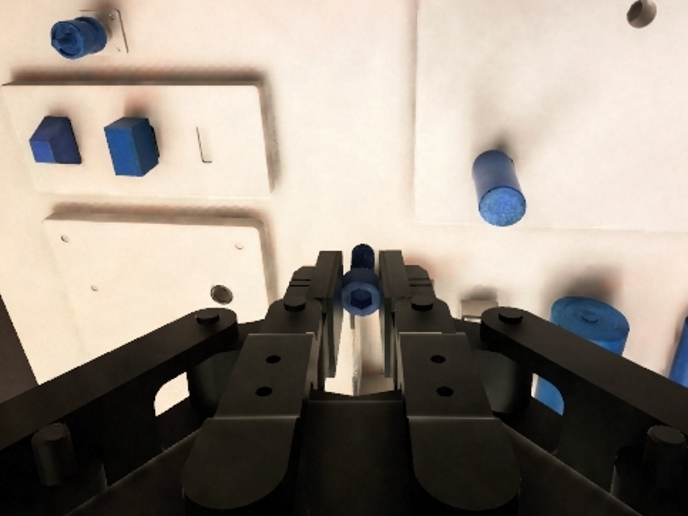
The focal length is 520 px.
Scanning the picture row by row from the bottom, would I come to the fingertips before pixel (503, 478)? No.
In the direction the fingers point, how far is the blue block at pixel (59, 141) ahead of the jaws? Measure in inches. Still 3.1 inches.
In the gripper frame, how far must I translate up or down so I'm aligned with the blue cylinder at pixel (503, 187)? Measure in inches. The gripper's vertical error to the blue cylinder at pixel (503, 187), expressed in its own frame, is 1.0 inches up.
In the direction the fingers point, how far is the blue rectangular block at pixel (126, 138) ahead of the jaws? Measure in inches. Still 2.7 inches.
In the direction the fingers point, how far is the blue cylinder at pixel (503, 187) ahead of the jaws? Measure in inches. Still 1.1 inches.
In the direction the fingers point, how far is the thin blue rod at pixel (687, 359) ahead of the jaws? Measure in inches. Still 2.9 inches.
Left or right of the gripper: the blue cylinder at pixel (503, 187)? That's right.
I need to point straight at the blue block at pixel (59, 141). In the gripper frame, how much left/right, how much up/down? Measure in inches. Go 5.1 inches to the left and 1.3 inches up.
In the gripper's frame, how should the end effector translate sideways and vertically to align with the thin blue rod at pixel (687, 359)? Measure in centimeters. The in-plane displacement from the gripper axis to the thin blue rod at pixel (687, 359) amounts to 15.1 centimeters to the right and 6.7 centimeters down.
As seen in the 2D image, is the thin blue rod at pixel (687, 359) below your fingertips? Yes.
